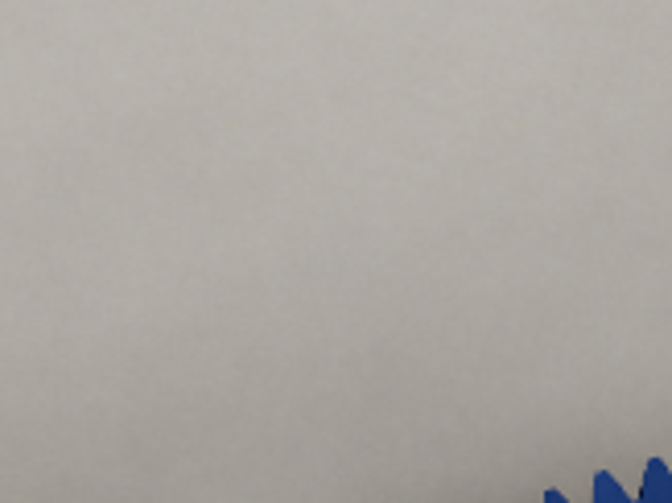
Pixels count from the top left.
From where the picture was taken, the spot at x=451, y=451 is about 14.6 cm away.
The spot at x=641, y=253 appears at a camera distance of 15.0 cm.
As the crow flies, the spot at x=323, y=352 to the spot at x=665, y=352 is 2.6 cm.
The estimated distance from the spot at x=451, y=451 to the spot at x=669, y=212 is 2.5 cm.
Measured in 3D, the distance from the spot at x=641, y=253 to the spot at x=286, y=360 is 2.8 cm.
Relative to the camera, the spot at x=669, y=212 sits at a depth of 15.1 cm.
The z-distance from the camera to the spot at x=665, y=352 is 14.7 cm.
